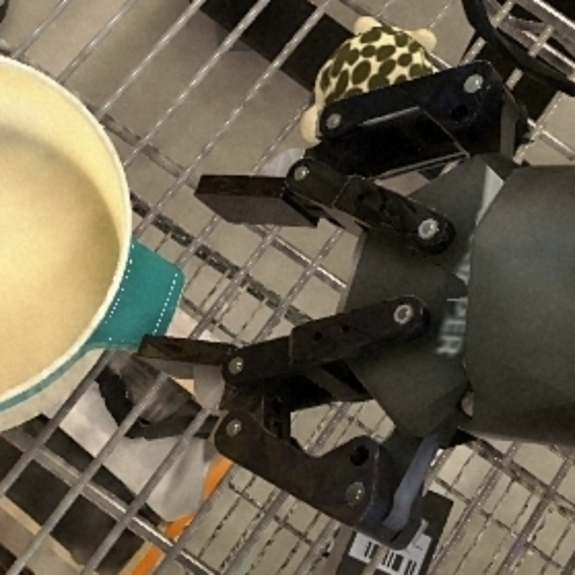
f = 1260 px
(1) The point at <9, 172> is how far from the camera? Answer in inches. Leave out the unit.
Solution: 18.6
(2) Depth to the point at <559, 287>, please. Answer in inches. Leave out the unit.
Solution: 11.5
(3) How far away from the viewer does the point at <392, 54> sit? Answer in inches. Leave out the unit.
Solution: 18.7
(4) camera to the point at <64, 472> distance pls
Answer in inches. Leave out the unit.
Solution: 17.7
